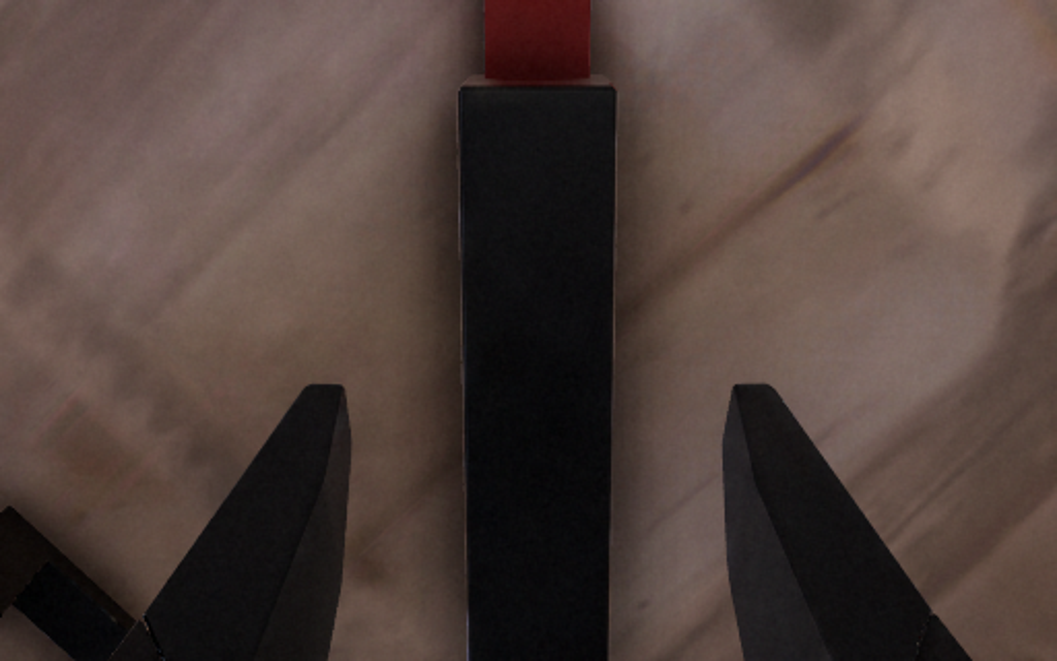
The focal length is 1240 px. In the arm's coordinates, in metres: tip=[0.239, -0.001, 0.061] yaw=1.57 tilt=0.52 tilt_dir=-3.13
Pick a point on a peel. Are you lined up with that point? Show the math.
Peel: at (566, 348)
Going straight down, the gripper lands at: (541, 350)
Error right in the image ≈ 0.003 m
Error up in the image ≈ 0.001 m
Image right, in the arm's axes = (cos(yaw), sin(yaw)) = (cos(1.57), sin(1.57)) = (0.001, 1.000)
Image up, in the arm's axes = (-sin(yaw), cos(yaw)) = (-1.000, 0.001)
Move = error right × image right + error up × image up = 0.003 × (0.001, 1.000) + 0.001 × (-1.000, 0.001) = (-0.001, 0.003) m
New position = tip + move = (0.239, -0.001) + (-0.001, 0.003) = (0.238, 0.002) m
Distance to move = √((-0.001)² + 0.003²) = 0.003 m
Lined up (within 0.02 m)? 0.003 < 0.02, so yes
